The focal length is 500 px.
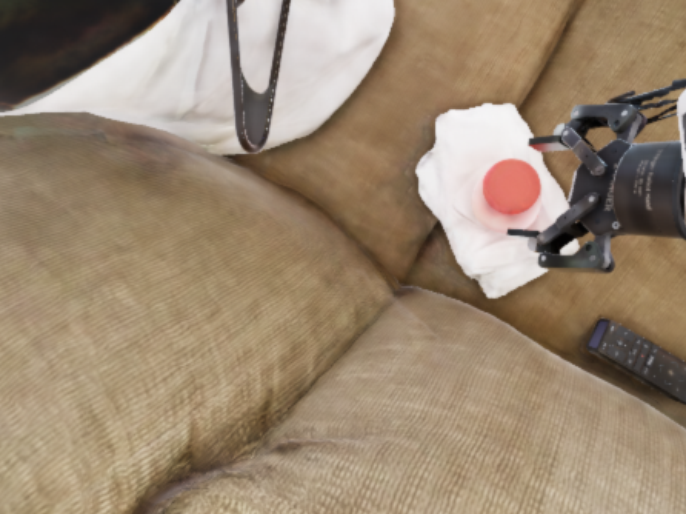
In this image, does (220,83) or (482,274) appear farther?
(482,274)

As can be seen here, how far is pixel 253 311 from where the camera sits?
0.43 m

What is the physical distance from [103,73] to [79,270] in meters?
0.14

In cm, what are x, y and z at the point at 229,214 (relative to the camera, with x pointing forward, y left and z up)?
(49.0, 10.6, 4.0)

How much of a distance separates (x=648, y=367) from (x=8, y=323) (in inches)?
23.01

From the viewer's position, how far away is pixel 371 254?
642 mm

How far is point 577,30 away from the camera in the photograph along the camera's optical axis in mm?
557

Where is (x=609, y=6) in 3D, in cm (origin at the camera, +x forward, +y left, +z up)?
(54.5, -30.3, 28.3)

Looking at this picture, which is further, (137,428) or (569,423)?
(569,423)

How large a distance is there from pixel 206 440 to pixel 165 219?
0.611ft

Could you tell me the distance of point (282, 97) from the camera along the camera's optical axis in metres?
0.50

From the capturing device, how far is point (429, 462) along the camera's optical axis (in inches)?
13.42

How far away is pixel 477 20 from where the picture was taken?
0.57 m

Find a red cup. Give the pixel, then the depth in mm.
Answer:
(500,194), 481 mm

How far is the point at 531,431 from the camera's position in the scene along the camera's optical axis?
378mm

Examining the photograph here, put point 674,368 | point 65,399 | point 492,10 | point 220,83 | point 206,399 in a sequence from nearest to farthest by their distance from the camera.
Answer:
point 65,399, point 206,399, point 220,83, point 674,368, point 492,10

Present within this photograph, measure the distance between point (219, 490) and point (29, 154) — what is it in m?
0.33

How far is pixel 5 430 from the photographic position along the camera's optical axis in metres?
0.31
